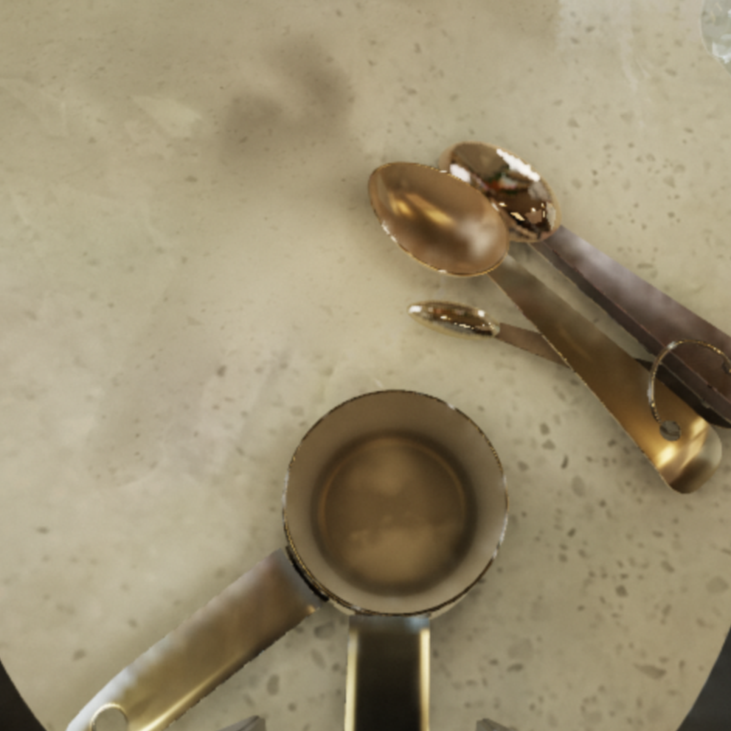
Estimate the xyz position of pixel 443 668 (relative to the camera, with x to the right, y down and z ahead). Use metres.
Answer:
(0.021, 0.080, 0.188)

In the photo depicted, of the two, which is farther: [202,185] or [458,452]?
[202,185]

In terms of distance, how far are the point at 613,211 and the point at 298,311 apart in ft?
0.373

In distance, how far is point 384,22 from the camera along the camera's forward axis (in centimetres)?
28.9

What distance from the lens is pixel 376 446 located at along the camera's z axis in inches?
8.05

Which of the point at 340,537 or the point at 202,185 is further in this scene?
the point at 202,185

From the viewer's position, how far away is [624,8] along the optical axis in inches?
11.34

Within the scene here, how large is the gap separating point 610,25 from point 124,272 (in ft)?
0.685

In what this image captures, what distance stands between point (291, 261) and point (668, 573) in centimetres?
15.1

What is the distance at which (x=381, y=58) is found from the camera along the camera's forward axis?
0.281 metres

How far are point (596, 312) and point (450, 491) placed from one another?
0.260 feet

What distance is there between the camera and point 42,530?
207mm

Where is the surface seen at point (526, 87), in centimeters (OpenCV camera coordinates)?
(6.1, -10.4, 27.2)

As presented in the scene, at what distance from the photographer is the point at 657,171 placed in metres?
0.254

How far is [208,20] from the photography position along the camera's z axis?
0.957 feet

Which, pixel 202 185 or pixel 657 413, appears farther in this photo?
pixel 202 185

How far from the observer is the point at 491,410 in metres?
0.218

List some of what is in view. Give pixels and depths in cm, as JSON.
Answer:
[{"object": "measuring spoons", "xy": [449, 210], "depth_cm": 24.2}, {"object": "small metal measuring cup", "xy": [356, 525], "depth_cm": 19.8}]
